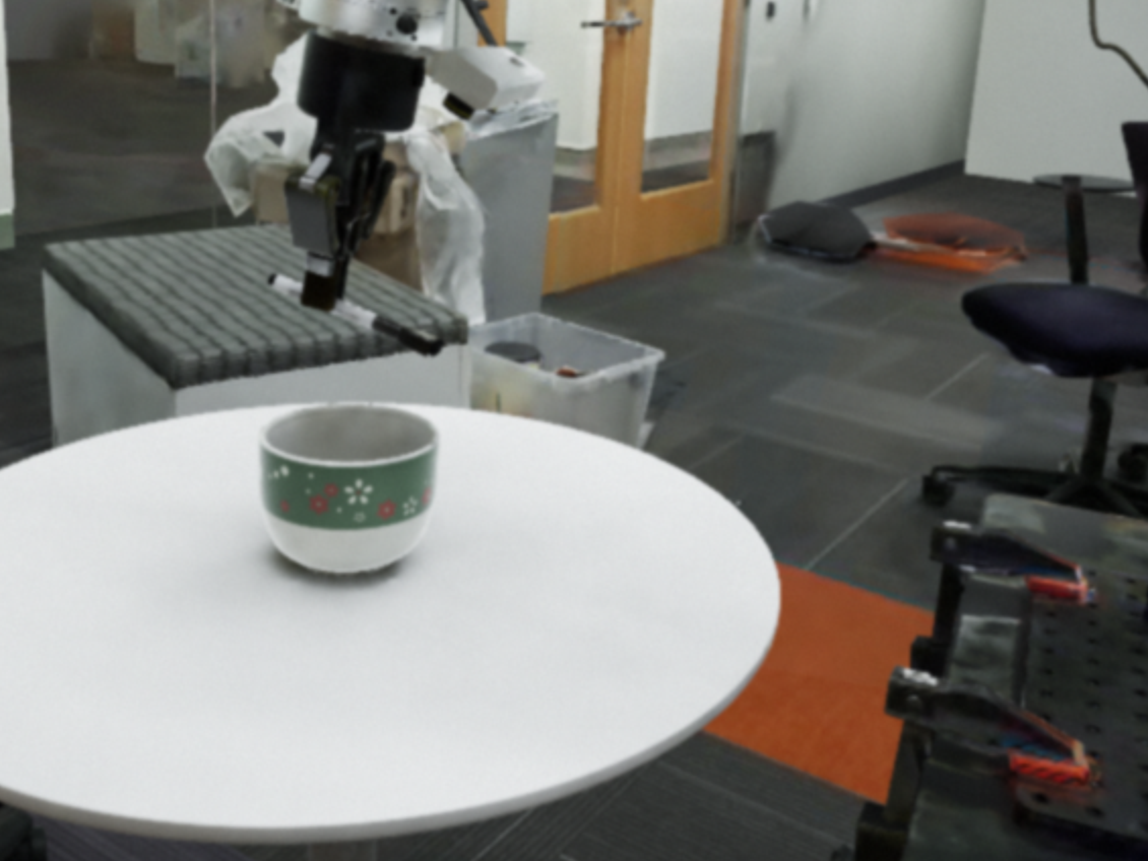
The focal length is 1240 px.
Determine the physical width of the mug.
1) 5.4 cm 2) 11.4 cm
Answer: 2) 11.4 cm
